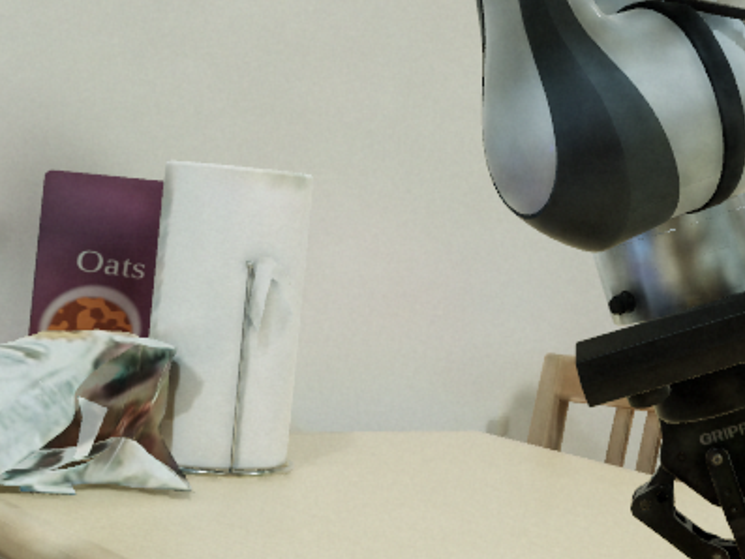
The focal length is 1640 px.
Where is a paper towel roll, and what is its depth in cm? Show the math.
Pixel: (216, 250)
Opposite edges: (211, 468), (239, 167)
Apparent size = √((239 − 211)² + (468 − 167)²) = 302 px
Physical size ≈ 28.1 cm
Depth = focal length × physical size ÷ apparent size = 1640 × 28.1 ÷ 302 = 152.6 cm
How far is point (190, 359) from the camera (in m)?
1.522
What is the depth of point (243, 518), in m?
1.334
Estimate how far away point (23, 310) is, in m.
1.742
